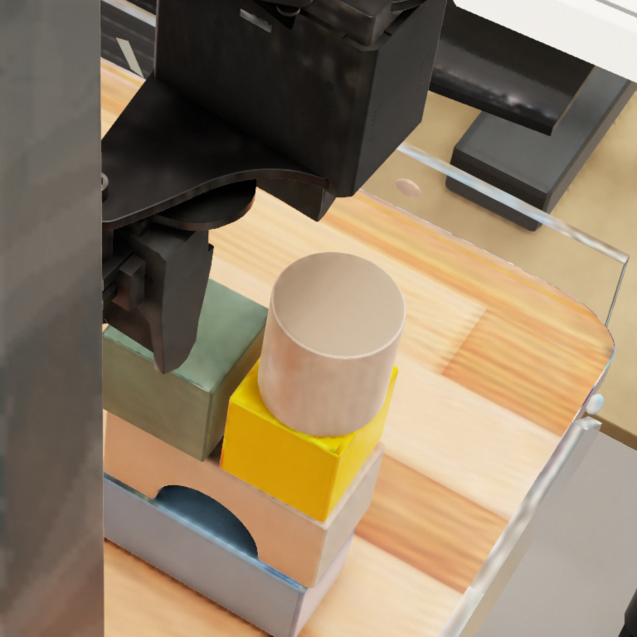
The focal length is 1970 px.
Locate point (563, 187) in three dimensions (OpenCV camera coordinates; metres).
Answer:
(0.135, -0.073, 1.087)

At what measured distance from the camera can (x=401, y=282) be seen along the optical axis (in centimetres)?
57.8

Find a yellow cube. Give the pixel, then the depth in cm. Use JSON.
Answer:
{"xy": [249, 437], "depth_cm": 44.5}

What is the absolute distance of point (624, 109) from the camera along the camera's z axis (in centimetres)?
115.6

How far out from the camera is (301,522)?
0.458m

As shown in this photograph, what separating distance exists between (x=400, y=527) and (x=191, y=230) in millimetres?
173

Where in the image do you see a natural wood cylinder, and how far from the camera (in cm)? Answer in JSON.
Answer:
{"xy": [347, 313], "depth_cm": 41.8}

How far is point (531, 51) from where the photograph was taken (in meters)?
0.681

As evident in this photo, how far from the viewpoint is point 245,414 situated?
1.440ft

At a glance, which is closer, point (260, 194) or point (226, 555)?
point (226, 555)

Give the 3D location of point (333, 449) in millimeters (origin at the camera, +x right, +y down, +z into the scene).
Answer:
(3, 29, 433)

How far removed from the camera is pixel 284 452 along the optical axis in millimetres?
442

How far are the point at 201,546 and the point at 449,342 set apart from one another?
11.4 centimetres

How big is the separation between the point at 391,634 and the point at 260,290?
4.53 inches

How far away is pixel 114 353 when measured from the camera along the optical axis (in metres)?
0.447

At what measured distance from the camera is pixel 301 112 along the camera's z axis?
36.3 cm

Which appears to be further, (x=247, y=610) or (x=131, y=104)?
(x=247, y=610)

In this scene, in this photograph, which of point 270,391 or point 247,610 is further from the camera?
point 247,610

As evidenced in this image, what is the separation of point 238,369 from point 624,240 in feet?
2.205
